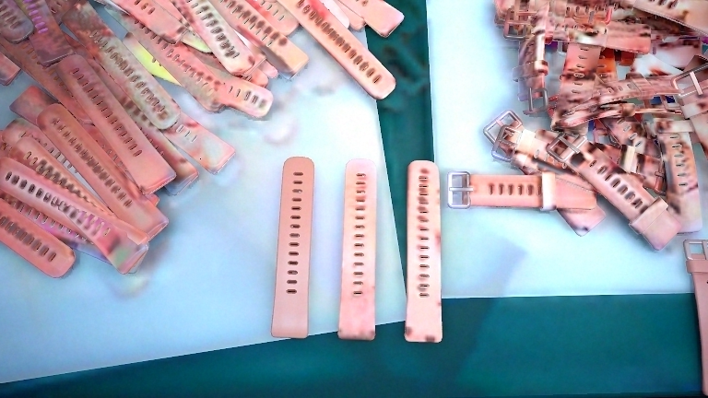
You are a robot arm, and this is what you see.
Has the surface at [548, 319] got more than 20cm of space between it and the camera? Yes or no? yes
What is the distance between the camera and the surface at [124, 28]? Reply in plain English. The depth is 33.1cm.
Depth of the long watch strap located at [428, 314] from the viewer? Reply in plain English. 29.1cm.
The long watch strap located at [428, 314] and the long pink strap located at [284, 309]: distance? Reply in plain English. Somewhere around 7.8cm.
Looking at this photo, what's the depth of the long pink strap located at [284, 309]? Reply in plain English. Approximately 29.2cm.
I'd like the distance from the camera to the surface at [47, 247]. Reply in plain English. 29.6cm from the camera.
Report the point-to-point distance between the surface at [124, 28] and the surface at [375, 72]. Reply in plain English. About 15.6cm apart.
